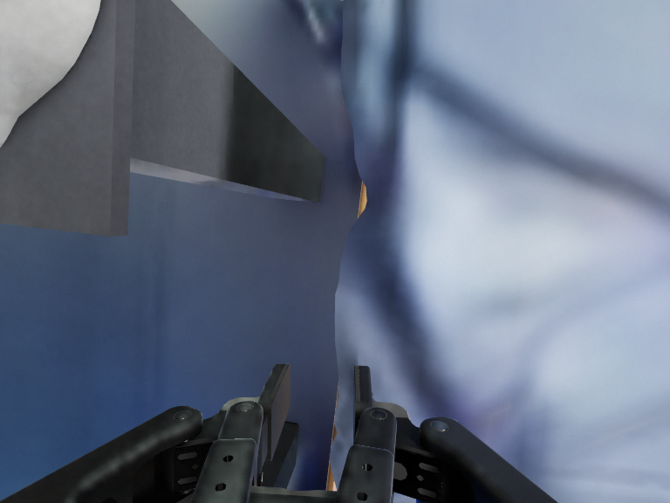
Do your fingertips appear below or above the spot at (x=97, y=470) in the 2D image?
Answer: Above.
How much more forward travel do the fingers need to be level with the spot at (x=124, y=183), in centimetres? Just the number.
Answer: 2.2
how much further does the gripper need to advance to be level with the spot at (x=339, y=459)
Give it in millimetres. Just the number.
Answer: 9
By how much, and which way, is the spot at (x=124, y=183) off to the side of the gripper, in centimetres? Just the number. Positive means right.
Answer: -10.5
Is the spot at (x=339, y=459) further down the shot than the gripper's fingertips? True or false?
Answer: True.
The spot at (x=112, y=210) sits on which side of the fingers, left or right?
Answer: left
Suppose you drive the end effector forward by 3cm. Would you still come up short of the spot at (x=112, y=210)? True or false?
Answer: False.
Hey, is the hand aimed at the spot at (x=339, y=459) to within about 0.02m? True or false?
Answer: False.
